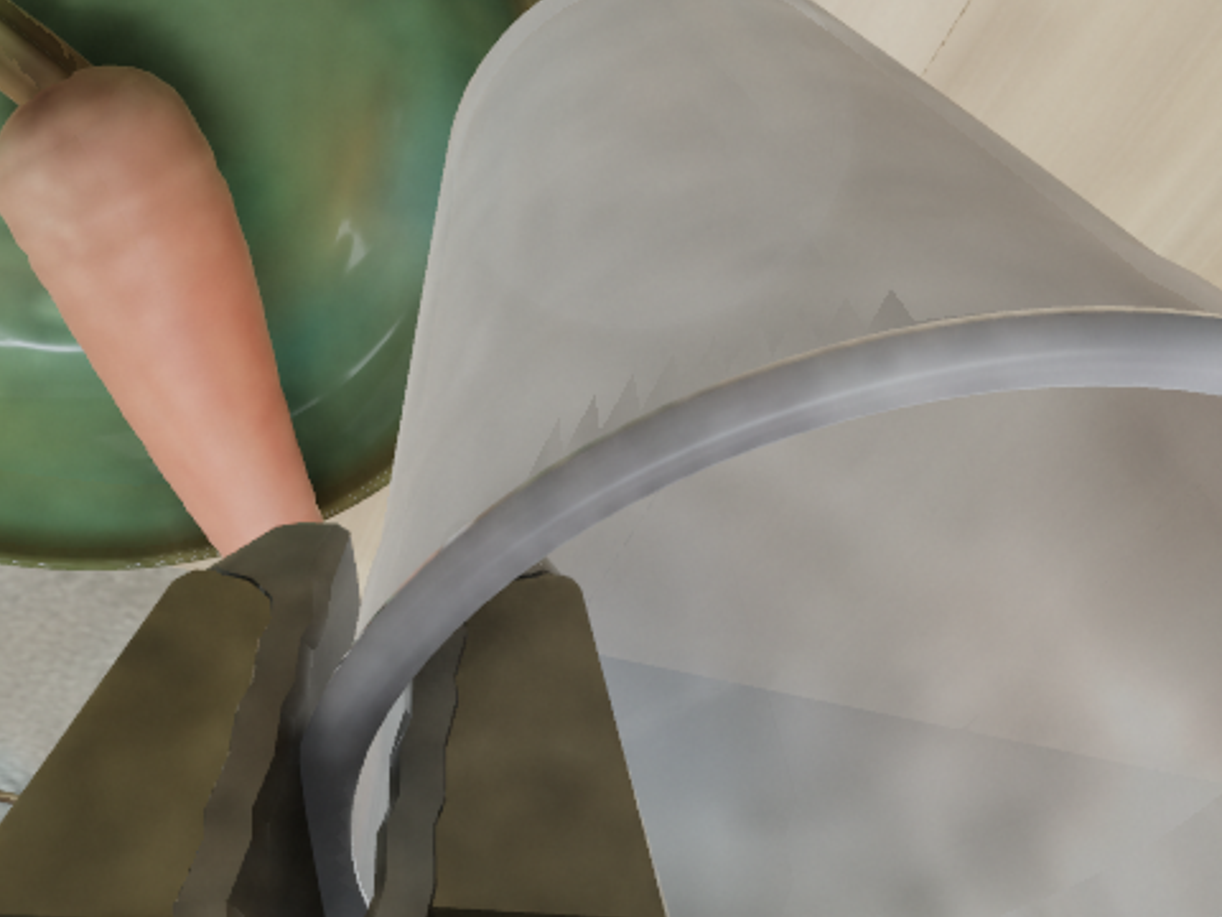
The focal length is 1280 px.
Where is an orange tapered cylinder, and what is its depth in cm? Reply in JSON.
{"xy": [182, 345], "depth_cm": 24.1}
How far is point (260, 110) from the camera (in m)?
0.263
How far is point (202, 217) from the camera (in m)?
0.238
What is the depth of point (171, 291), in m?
0.237
